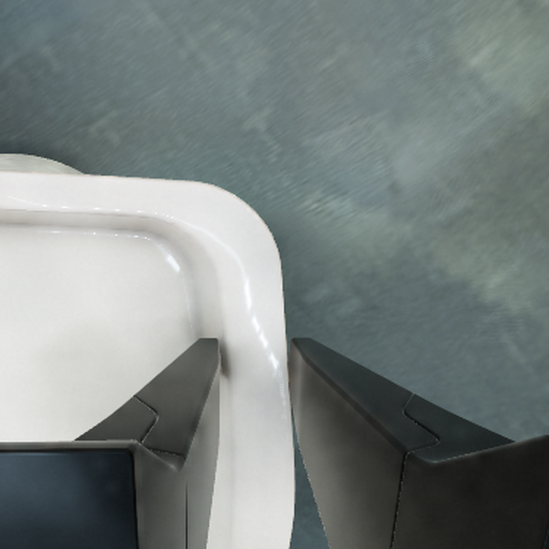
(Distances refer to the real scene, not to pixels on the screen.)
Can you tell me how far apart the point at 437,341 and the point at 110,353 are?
0.588 feet

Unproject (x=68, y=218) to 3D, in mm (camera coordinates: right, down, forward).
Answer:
(-41, -11, 99)

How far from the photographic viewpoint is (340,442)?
3.11 inches

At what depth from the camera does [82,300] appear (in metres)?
0.111

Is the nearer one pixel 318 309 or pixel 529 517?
pixel 529 517

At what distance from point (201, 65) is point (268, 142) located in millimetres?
41

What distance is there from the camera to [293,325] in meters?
0.249

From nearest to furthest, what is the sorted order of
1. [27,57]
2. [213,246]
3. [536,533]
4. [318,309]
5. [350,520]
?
1. [536,533]
2. [350,520]
3. [213,246]
4. [27,57]
5. [318,309]

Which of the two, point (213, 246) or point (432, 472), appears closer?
point (432, 472)

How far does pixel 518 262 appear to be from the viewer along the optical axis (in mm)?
242

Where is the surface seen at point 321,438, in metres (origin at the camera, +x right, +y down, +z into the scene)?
(0.007, 0.027, 0.087)

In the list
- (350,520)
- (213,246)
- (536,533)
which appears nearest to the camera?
(536,533)

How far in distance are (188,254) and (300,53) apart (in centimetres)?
13.6

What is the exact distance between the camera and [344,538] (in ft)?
0.259

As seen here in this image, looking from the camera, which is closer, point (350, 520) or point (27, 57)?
point (350, 520)

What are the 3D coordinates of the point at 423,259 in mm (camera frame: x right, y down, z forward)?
(66, -7, 240)

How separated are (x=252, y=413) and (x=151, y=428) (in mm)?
49

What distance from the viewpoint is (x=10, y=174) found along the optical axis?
0.092 m

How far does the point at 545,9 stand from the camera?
207 mm

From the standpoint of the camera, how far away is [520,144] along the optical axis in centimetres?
22.4

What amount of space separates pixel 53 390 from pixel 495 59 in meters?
0.201

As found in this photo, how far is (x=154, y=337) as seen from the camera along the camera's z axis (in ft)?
0.375

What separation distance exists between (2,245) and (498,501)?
10.2 cm
